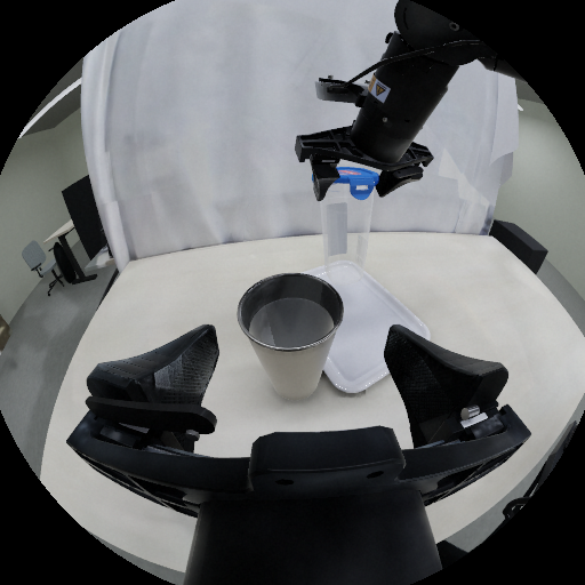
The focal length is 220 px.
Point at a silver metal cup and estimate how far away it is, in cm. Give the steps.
Location: (277, 320)
Edges: (270, 276), (322, 370)
Apparent span = sqrt((322 - 270)^2 + (370 - 276)^2) = 107 px
Physical span: about 10.6 cm
Distance = focal length * physical span / apparent span = 220 * 10.6 / 107 = 21.8 cm
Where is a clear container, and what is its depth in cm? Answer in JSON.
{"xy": [338, 221], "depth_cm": 27.0}
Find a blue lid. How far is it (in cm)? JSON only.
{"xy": [360, 176], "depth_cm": 22.5}
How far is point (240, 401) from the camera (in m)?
0.255
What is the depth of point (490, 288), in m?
0.391
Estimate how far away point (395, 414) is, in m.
0.228
